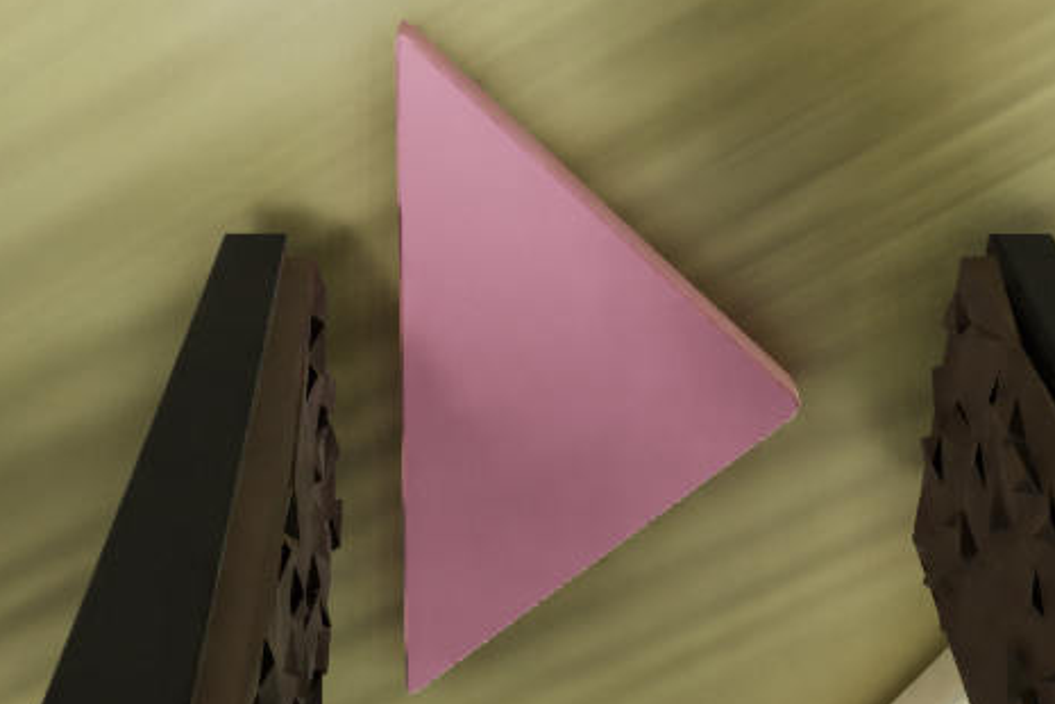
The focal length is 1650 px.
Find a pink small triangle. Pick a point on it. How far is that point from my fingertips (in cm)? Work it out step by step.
Where the fingertips would meet: pixel (630, 402), depth ~ 11.4 cm
Pink small triangle: pixel (559, 294), depth ~ 11.4 cm
Forward = object depth - fingertip depth = 11.4 - 11.4 = 0.0 cm
Right of the fingertips ~ -0.5 cm
Down from the fingertips ~ -0.7 cm
Straight-line distance = sqrt(forward**2 + right**2 + down**2) = sqrt(0.0**2 + (-0.5)**2 + (-0.7)**2) = 0.9 cm
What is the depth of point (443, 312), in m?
0.115
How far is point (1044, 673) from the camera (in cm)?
8.9
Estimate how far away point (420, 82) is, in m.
0.106
